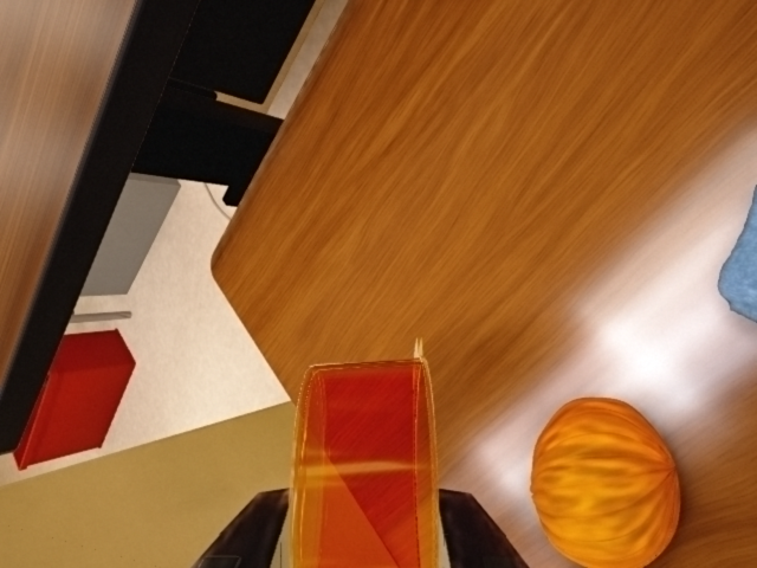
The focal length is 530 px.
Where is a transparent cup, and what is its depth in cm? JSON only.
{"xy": [387, 510], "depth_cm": 14.2}
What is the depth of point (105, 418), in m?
1.792
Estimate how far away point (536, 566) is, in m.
0.229
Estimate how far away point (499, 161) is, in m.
0.235
